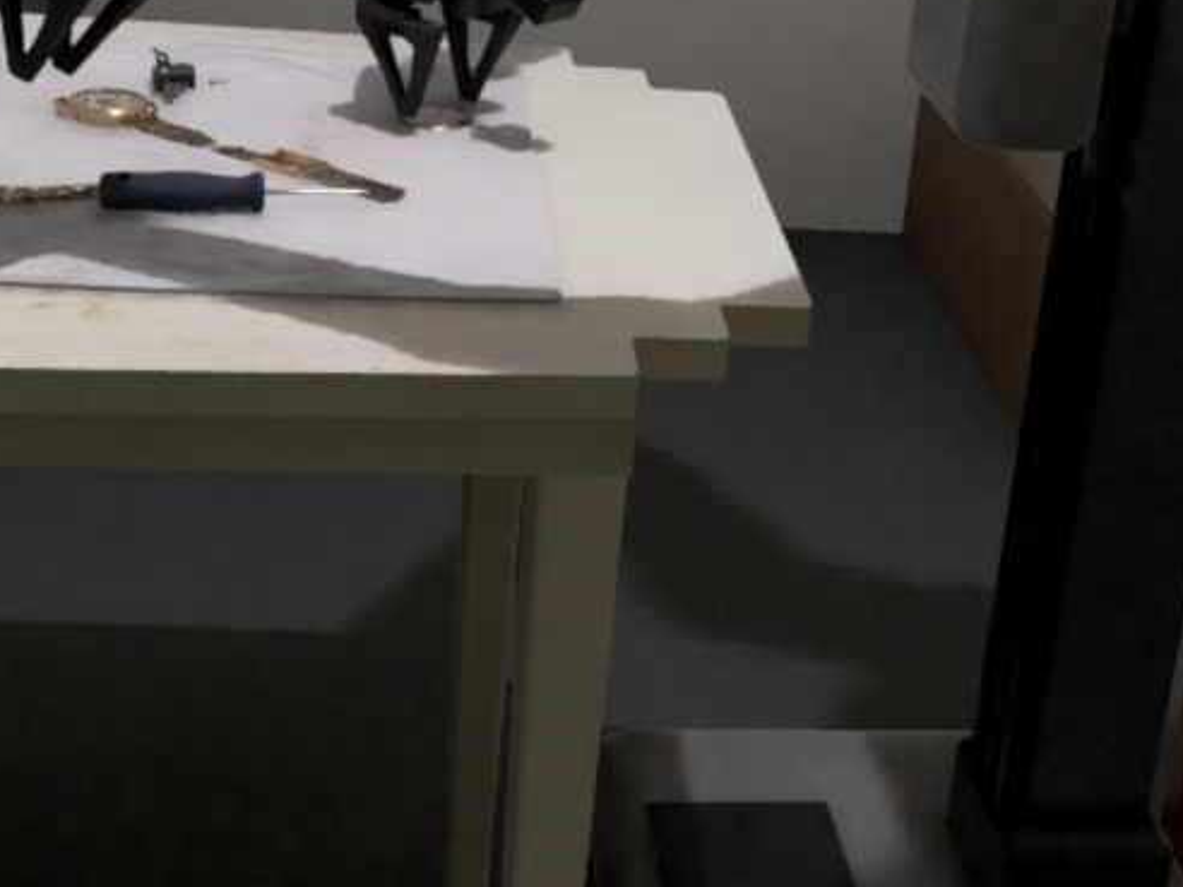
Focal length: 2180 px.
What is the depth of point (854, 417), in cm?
297.0
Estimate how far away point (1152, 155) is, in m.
1.438
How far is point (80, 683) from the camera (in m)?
2.191
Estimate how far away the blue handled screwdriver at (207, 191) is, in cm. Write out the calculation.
Real size: about 16.4 cm
Opposite edges: (99, 191), (372, 191)
Apparent size = 372 - 99 = 273 px
Depth = focal length * real size / apparent size = 2180 * 16.4 / 273 = 131.0 cm
